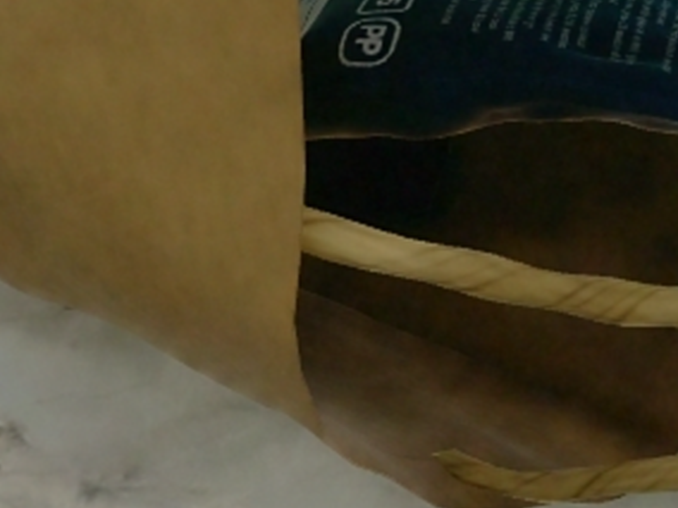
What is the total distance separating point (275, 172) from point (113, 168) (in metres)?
0.019

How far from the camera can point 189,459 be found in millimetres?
265

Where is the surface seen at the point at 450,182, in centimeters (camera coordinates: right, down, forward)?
(2.7, -1.7, 27.1)

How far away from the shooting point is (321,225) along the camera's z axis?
0.308 ft

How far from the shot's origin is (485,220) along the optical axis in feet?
0.852

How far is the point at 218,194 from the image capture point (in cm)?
9.6

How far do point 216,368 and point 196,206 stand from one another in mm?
28

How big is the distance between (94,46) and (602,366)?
0.531 ft

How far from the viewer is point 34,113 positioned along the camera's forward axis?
10.5 centimetres

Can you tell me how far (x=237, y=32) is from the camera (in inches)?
3.39

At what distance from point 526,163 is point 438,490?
13.4 cm

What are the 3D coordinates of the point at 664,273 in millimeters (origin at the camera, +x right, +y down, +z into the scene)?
(70, 4, 239)

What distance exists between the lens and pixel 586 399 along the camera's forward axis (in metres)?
0.231

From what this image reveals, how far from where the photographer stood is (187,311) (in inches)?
4.32

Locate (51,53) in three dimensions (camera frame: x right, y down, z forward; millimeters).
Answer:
(-24, -17, 100)

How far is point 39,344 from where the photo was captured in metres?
0.297
